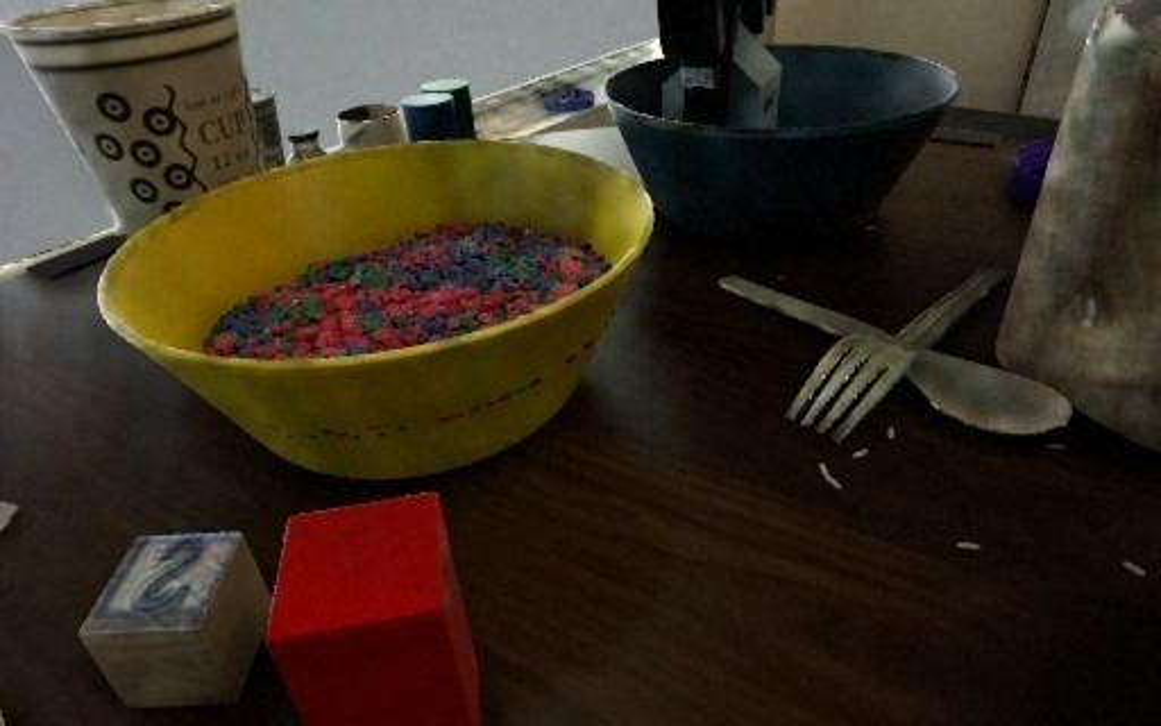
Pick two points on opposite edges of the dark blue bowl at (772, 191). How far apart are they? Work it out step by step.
Physical size ≈ 13.8 cm
Edges: (624, 142), (927, 142)
Size in the image = 927 − 624 = 303 px
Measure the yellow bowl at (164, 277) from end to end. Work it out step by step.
Physical size ≈ 14.7 cm
Edges: (99, 309), (614, 309)
Size in the image = 614 − 99 = 515 px
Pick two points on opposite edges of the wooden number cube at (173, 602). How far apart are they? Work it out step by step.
Physical size ≈ 3.9 cm
Edges: (170, 535), (179, 705)
Size in the image = √((179 − 170)² + (705 − 535)²) = 170 px
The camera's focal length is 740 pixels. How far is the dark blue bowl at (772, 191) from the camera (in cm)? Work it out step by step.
Distance = focal length × physical size / size in the image = 740 × 13.8 / 303 = 33.7 cm
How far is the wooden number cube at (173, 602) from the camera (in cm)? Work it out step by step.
Distance = focal length × physical size / size in the image = 740 × 3.9 / 170 = 17.0 cm
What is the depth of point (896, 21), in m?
1.712
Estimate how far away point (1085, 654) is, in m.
0.173
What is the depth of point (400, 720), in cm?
14.0
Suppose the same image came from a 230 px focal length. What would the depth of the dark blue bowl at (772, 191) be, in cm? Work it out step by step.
Distance = focal length × physical size / size in the image = 230 × 13.8 / 303 = 10.5 cm
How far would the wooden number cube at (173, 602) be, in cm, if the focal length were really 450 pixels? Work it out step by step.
Distance = focal length × physical size / size in the image = 450 × 3.9 / 170 = 10.3 cm
